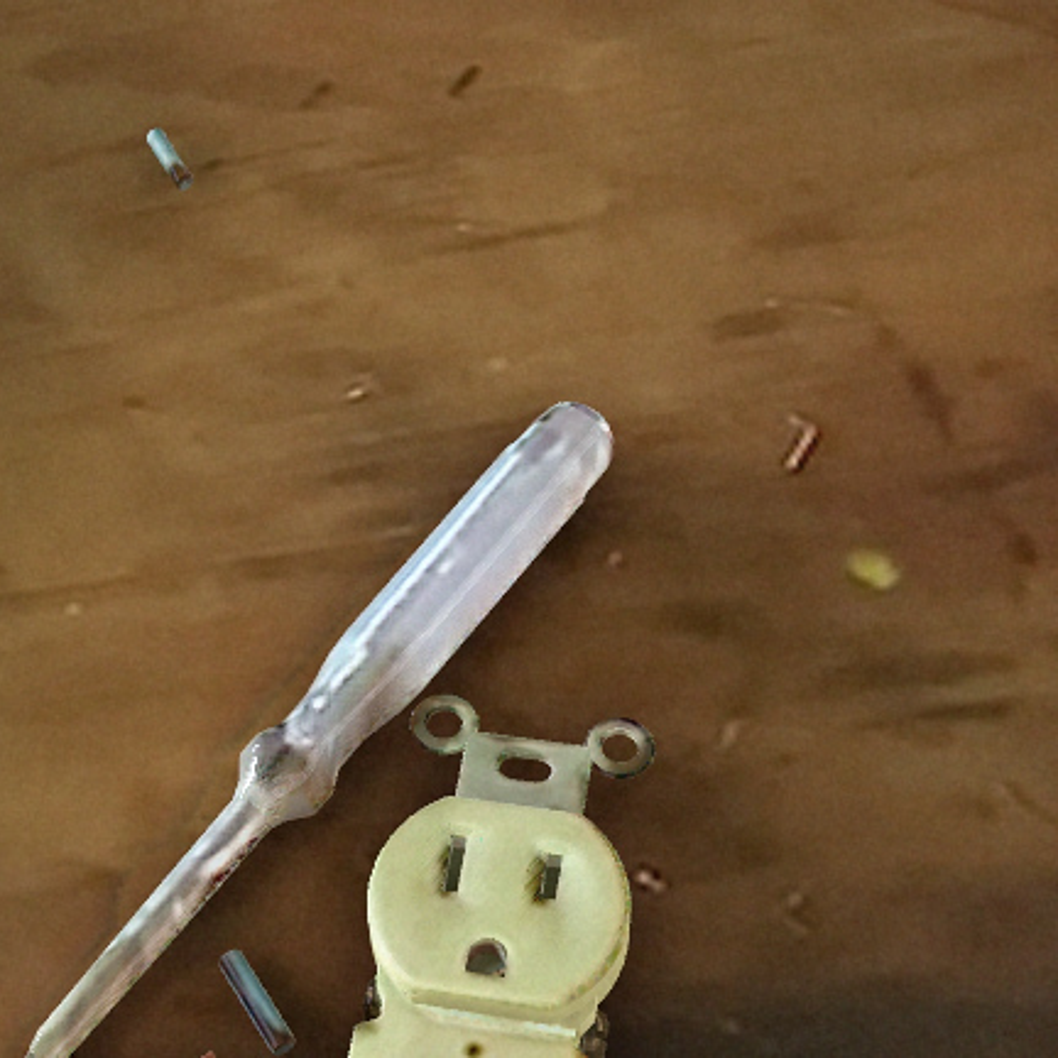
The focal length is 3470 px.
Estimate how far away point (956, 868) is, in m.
0.47
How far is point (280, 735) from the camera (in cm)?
47.6
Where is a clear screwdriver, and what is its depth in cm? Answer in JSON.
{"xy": [520, 476], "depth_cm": 49.5}
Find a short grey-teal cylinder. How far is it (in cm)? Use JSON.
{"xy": [268, 1027], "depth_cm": 46.0}
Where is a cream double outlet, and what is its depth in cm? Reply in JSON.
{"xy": [513, 882], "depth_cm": 45.4}
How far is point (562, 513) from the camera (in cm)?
49.6
